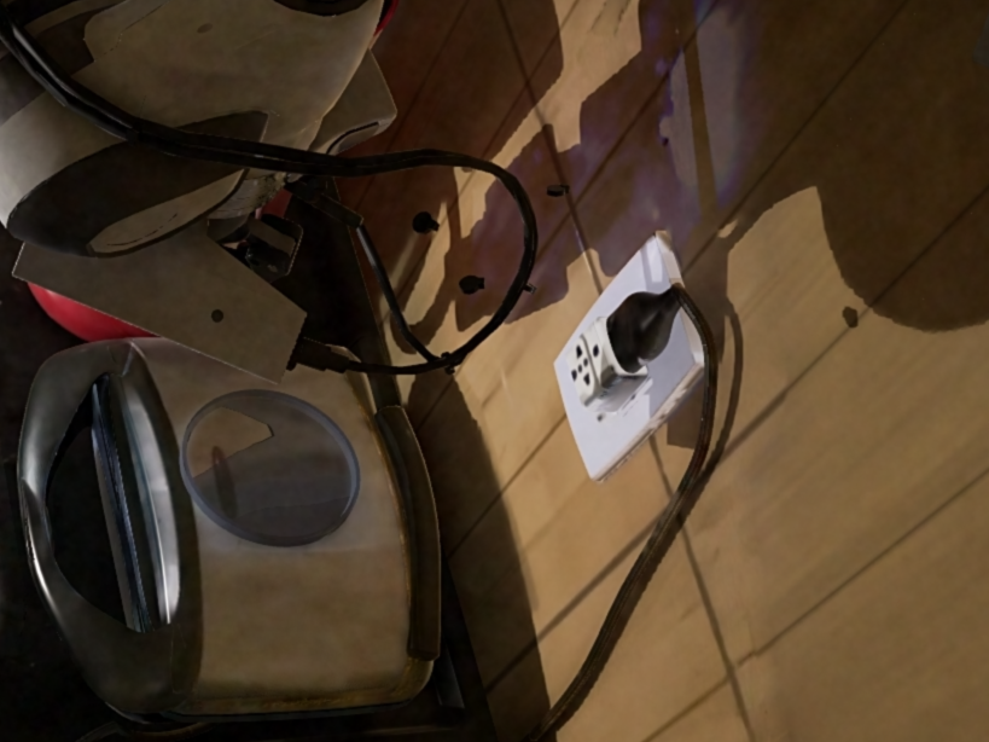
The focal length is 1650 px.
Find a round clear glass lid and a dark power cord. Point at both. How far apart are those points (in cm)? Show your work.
Round clear glass lid: at (256, 482), depth: about 91.5 cm
Dark power cord: at (593, 659), depth: about 87.2 cm
Gap in the image plane: about 20.4 cm
Depth gap = 91.5 - 87.2 = 4.3 cm
Straight-line distance = sqrt(gap in the image plane^2 + depth gap^2) = sqrt(20.4^2 + 4.3^2) = 20.8 cm
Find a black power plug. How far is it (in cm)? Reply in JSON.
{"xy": [630, 324], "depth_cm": 79.6}
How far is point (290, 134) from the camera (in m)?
0.69
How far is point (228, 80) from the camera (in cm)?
62.0
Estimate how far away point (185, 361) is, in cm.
95.0
